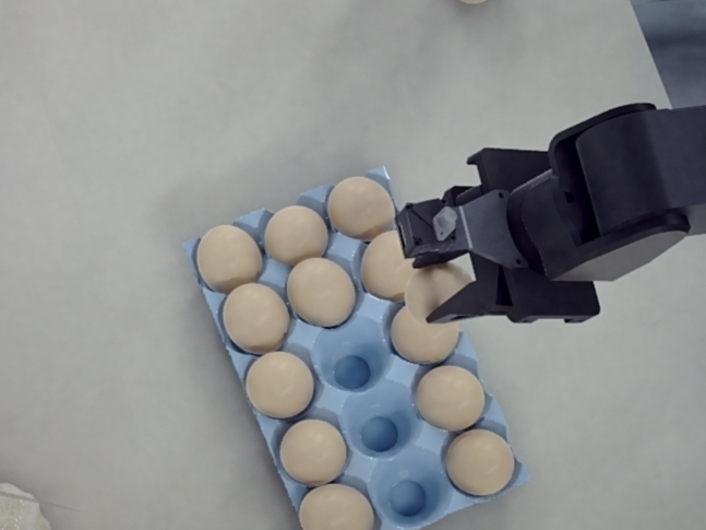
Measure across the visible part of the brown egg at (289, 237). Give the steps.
Real size: about 4.0 cm
Opposite edges: (266, 245), (325, 225)
Size in the image = sqrt((325 - 266)^2 + (245 - 225)^2) = 62 px
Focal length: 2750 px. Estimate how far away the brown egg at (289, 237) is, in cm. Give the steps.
Depth = focal length * real size / size in the image = 2750 * 4.0 / 62 = 177.4 cm
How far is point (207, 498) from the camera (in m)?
1.75
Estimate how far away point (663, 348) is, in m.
1.78
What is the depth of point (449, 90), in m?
1.86
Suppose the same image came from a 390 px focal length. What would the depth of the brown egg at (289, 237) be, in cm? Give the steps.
Depth = focal length * real size / size in the image = 390 * 4.0 / 62 = 25.2 cm
